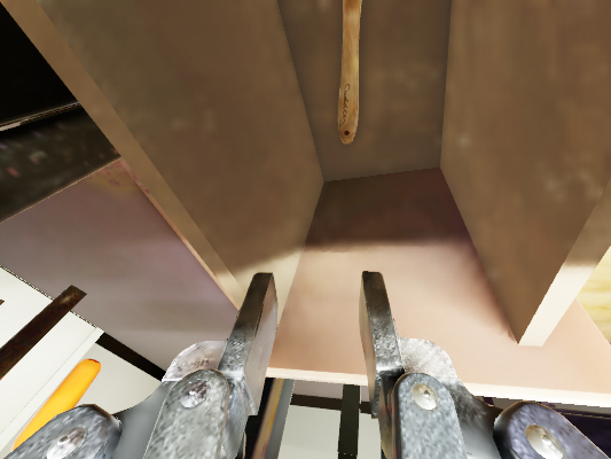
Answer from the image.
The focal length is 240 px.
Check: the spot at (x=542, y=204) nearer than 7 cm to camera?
nope
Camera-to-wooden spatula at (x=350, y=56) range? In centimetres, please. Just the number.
23.5
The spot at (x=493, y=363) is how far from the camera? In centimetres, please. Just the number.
13.1
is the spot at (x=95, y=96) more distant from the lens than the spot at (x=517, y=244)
nope
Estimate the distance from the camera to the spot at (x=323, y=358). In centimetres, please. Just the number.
16.3
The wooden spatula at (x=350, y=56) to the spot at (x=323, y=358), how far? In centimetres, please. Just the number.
26.7
